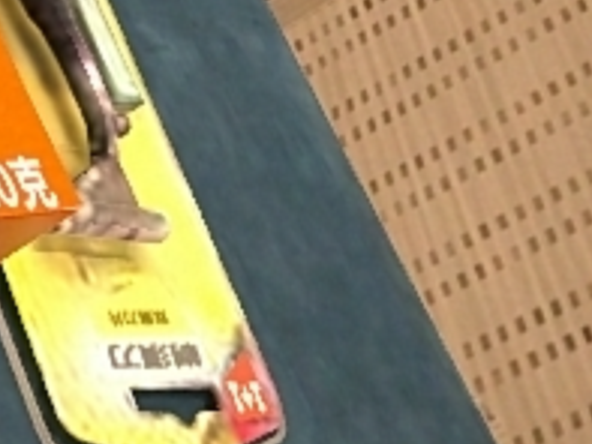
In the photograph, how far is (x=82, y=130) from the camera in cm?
38.9

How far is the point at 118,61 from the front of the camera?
0.409m

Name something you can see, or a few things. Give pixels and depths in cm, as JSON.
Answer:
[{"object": "razor", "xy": [109, 322], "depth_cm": 35.7}]

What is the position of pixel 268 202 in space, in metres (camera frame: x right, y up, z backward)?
(-0.008, 0.006, -0.469)

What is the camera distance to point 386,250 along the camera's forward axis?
52.6 centimetres

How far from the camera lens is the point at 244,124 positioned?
48.2 cm

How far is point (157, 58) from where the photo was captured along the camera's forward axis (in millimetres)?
453

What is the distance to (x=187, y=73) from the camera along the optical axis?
465mm

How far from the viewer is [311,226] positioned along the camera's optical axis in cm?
48.6

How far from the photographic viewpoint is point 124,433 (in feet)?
1.121
